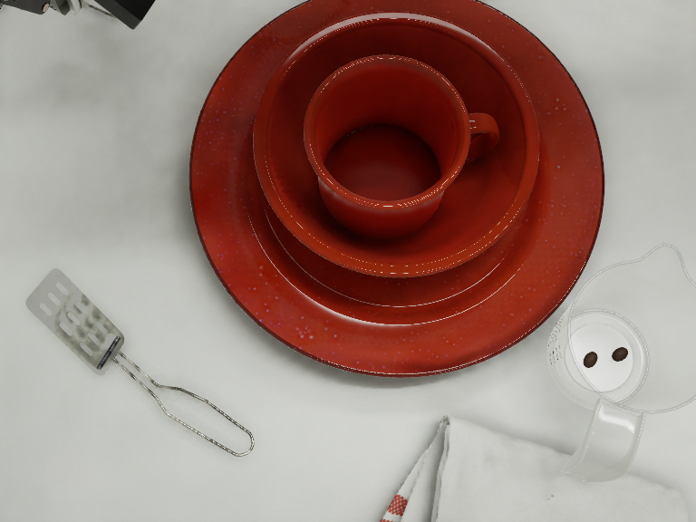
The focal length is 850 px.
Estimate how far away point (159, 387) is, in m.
0.527
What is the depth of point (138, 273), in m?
0.551
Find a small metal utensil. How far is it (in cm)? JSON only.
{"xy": [100, 357], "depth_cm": 53.4}
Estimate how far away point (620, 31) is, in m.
0.595
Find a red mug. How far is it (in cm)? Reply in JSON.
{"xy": [410, 159], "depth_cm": 54.8}
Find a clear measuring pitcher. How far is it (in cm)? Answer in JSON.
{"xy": [666, 301], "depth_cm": 49.6}
